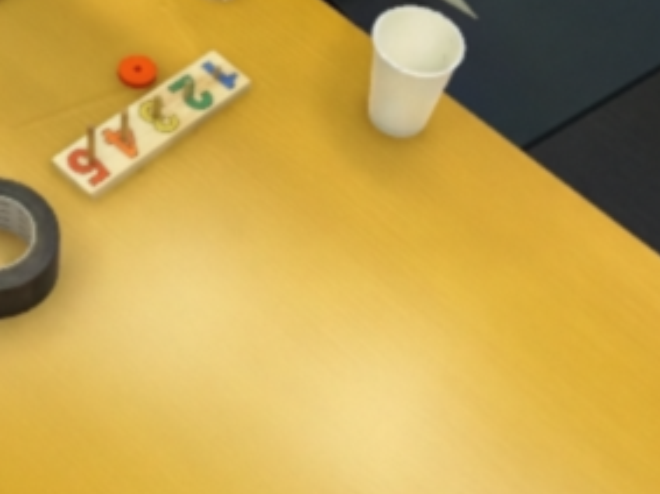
Straight-line distance, the black tape roll seen at (3, 287) to the wooden number peg board seen at (120, 143): 22 cm.
Relative to the camera, the black tape roll seen at (3, 287) sits at a depth of 129 cm.
From the lens, the white cup seen at (402, 82) is about 144 cm away.
The camera is separated from pixel (637, 469) by 134 cm.
In this image, the depth of the wooden number peg board seen at (120, 143) is roughly 144 cm.
